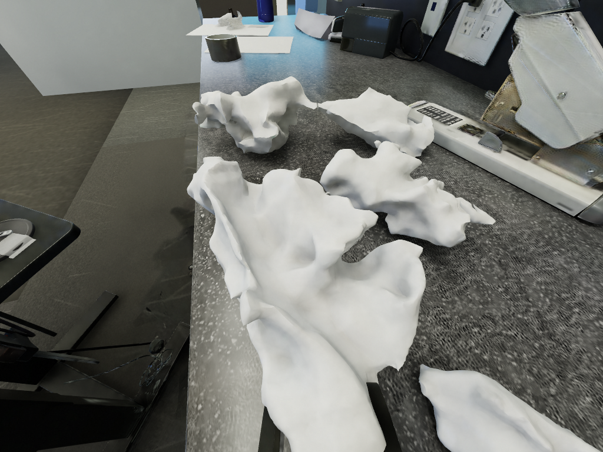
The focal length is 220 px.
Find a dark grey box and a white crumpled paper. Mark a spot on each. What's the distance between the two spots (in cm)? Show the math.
Dark grey box: pixel (369, 27), depth ≈ 64.1 cm
White crumpled paper: pixel (266, 245), depth ≈ 12.7 cm
Difference across the image ≈ 62.2 cm
Depth difference = 64.1 - 12.7 = 51.4 cm
Straight-line distance = sqrt(difference across the image^2 + depth difference^2) = sqrt(62.2^2 + 51.4^2) = 80.7 cm
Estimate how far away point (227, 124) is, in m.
0.308
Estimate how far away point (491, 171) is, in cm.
31.1
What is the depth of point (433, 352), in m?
0.172
